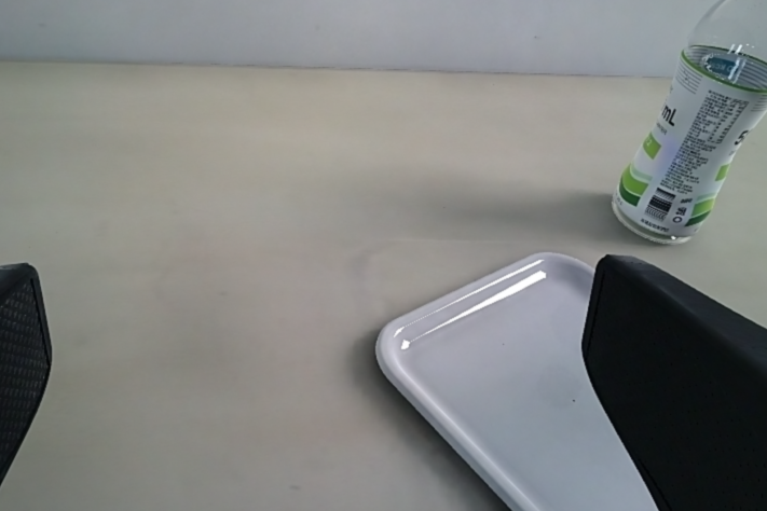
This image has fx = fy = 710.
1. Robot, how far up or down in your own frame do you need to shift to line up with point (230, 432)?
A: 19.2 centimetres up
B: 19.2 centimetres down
B
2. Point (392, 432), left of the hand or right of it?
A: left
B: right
B
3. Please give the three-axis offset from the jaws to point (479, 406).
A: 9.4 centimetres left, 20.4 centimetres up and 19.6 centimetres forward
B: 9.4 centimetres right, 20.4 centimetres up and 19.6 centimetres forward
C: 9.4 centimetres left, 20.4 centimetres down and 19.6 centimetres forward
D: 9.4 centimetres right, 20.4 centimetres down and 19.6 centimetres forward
D
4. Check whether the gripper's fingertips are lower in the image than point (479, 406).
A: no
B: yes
A
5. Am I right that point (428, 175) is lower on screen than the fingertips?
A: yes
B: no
B
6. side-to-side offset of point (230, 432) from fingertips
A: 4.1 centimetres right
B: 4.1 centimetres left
B
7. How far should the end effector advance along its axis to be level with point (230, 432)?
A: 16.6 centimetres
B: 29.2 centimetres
A
